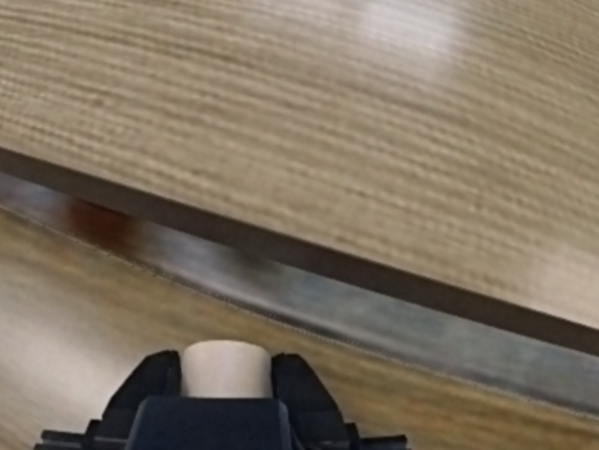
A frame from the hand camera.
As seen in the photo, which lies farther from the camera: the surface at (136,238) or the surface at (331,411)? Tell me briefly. It's the surface at (136,238).
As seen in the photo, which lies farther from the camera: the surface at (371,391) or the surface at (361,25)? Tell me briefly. It's the surface at (371,391).
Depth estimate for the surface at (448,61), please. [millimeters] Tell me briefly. Roughly 105 millimetres.
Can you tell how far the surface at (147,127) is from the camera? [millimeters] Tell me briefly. Depth: 90 millimetres.
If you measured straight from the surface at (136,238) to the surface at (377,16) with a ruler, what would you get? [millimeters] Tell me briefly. Estimated: 154 millimetres.
